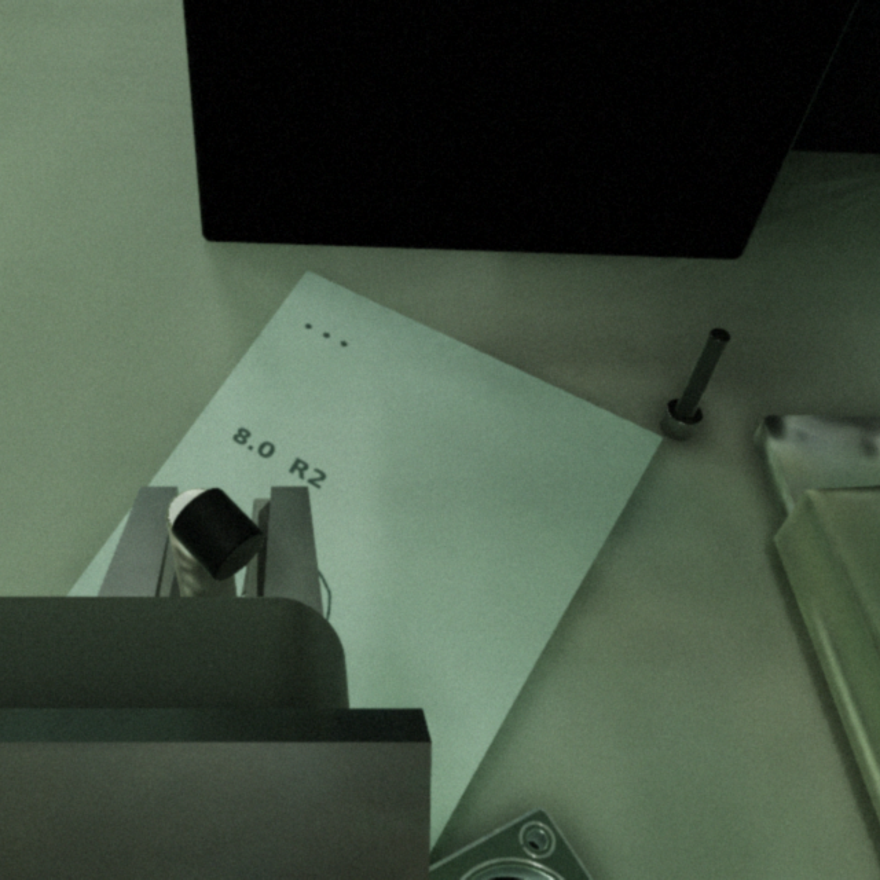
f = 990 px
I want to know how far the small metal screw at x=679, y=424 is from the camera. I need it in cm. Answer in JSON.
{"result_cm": 30.1}
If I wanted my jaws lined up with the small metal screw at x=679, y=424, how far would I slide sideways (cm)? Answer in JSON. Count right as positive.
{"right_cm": 12.2}
